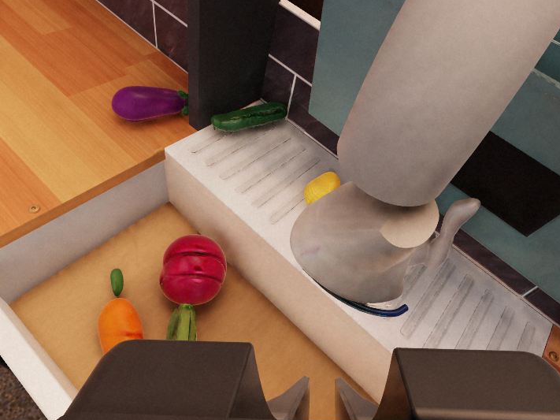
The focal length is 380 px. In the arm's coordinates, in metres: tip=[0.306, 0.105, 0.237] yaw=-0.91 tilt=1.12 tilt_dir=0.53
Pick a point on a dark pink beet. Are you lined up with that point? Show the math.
Dark pink beet: at (205, 259)
Where the gripper would land, going straight down: below the image
Error right in the image: about -0.065 m
Error up in the image: about 0.104 m
Image right, in the arm's axes = (cos(yaw), sin(yaw)) = (cos(-0.91), sin(-0.91)) = (0.614, -0.790)
Image up, in the arm's axes = (-sin(yaw), cos(yaw)) = (0.790, 0.614)
Move = error right * image right + error up * image up = -0.065 * (0.614, -0.790) + 0.104 * (0.790, 0.614) = (0.042, 0.115) m
Target = tip + move = (0.306, 0.105) + (0.042, 0.115) = (0.348, 0.220) m
Length of the move = sqrt(0.042^2 + 0.115^2) = 0.122 m
Lined up (within 0.02 m)? 0.122 >= 0.02, so no
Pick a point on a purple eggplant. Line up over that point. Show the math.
Purple eggplant: at (135, 102)
Where the gripper would land, going straight down: below the image
Error right in the image: about -0.140 m
Error up in the image: about 0.205 m
Image right, in the arm's axes = (cos(yaw), sin(yaw)) = (cos(-0.91), sin(-0.91)) = (0.614, -0.790)
Image up, in the arm's axes = (-sin(yaw), cos(yaw)) = (0.790, 0.614)
Move = error right * image right + error up * image up = -0.140 * (0.614, -0.790) + 0.205 * (0.790, 0.614) = (0.076, 0.236) m
Target = tip + move = (0.306, 0.105) + (0.076, 0.236) = (0.382, 0.341) m
Length of the move = sqrt(0.076^2 + 0.236^2) = 0.248 m
Already lined up (within 0.02 m)? 0.248 >= 0.02, so no
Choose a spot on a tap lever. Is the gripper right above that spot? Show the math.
Tap lever: at (459, 208)
Where the gripper would land, going straight down: below the image
Error right in the image: about 0.074 m
Error up in the image: about 0.094 m
Image right, in the arm's axes = (cos(yaw), sin(yaw)) = (cos(-0.91), sin(-0.91)) = (0.614, -0.790)
Image up, in the arm's axes = (-sin(yaw), cos(yaw)) = (0.790, 0.614)
Move = error right * image right + error up * image up = 0.074 * (0.614, -0.790) + 0.094 * (0.790, 0.614) = (0.120, -0.001) m
Target = tip + move = (0.306, 0.105) + (0.120, -0.001) = (0.426, 0.104) m
Length of the move = sqrt(0.120^2 + (-0.001)^2) = 0.120 m
Lined up (within 0.02 m)? 0.120 >= 0.02, so no
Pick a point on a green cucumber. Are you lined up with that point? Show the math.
Green cucumber: at (240, 122)
Where the gripper would land, going straight down: below the image
Error right in the image: about -0.057 m
Error up in the image: about 0.217 m
Image right, in the arm's axes = (cos(yaw), sin(yaw)) = (cos(-0.91), sin(-0.91)) = (0.614, -0.790)
Image up, in the arm's axes = (-sin(yaw), cos(yaw)) = (0.790, 0.614)
Move = error right * image right + error up * image up = -0.057 * (0.614, -0.790) + 0.217 * (0.790, 0.614) = (0.136, 0.178) m
Target = tip + move = (0.306, 0.105) + (0.136, 0.178) = (0.442, 0.283) m
Length of the move = sqrt(0.136^2 + 0.178^2) = 0.224 m
Lined up (within 0.02 m)? 0.224 >= 0.02, so no
